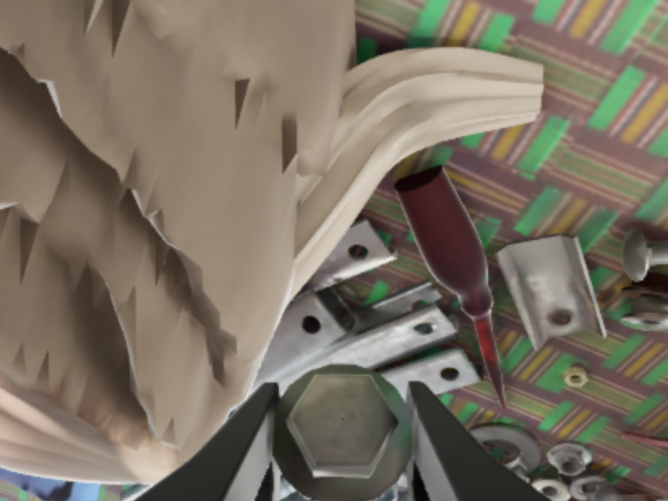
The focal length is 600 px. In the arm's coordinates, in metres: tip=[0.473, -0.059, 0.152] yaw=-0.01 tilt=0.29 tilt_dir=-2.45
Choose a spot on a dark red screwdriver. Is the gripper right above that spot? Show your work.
Dark red screwdriver: pixel (464, 266)
Where the gripper would land: (435, 81)
Error right in the picture: about 0.022 m
Error up in the picture: about -0.088 m
Picture right, in the arm's axes = (cos(yaw), sin(yaw)) = (cos(-0.01), sin(-0.01)) = (1.000, -0.010)
Picture up, in the arm's axes = (-sin(yaw), cos(yaw)) = (0.010, 1.000)
Move = error right * picture right + error up * picture up = 0.022 * (1.000, -0.010) + (-0.088) * (0.010, 1.000) = (0.021, -0.088) m
Goal = tip + move = (0.473, -0.059) + (0.021, -0.088) = (0.494, -0.147) m
Length of the move = sqrt(0.021^2 + (-0.088)^2) = 0.090 m
Lined up (within 0.02 m)? 0.090 >= 0.02, so no
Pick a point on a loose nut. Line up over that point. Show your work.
Loose nut: pixel (576, 487)
Where the gripper would land: (435, 81)
Error right in the picture: about 0.115 m
Error up in the picture: about -0.262 m
Picture right, in the arm's axes = (cos(yaw), sin(yaw)) = (cos(-0.01), sin(-0.01)) = (1.000, -0.010)
Picture up, in the arm's axes = (-sin(yaw), cos(yaw)) = (0.010, 1.000)
Move = error right * picture right + error up * picture up = 0.115 * (1.000, -0.010) + (-0.262) * (0.010, 1.000) = (0.112, -0.263) m
Goal = tip + move = (0.473, -0.059) + (0.112, -0.263) = (0.585, -0.322) m
Length of the move = sqrt(0.112^2 + (-0.263)^2) = 0.286 m
Lined up before moving (within 0.02 m)? 0.286 >= 0.02, so no
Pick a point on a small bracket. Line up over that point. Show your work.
Small bracket: pixel (552, 281)
Where the gripper would land: (435, 81)
Error right in the picture: about 0.067 m
Error up in the picture: about -0.106 m
Picture right, in the arm's axes = (cos(yaw), sin(yaw)) = (cos(-0.01), sin(-0.01)) = (1.000, -0.010)
Picture up, in the arm's axes = (-sin(yaw), cos(yaw)) = (0.010, 1.000)
Move = error right * picture right + error up * picture up = 0.067 * (1.000, -0.010) + (-0.106) * (0.010, 1.000) = (0.066, -0.107) m
Goal = tip + move = (0.473, -0.059) + (0.066, -0.107) = (0.539, -0.166) m
Length of the move = sqrt(0.066^2 + (-0.107)^2) = 0.126 m
Lined up before moving (within 0.02 m)? 0.126 >= 0.02, so no
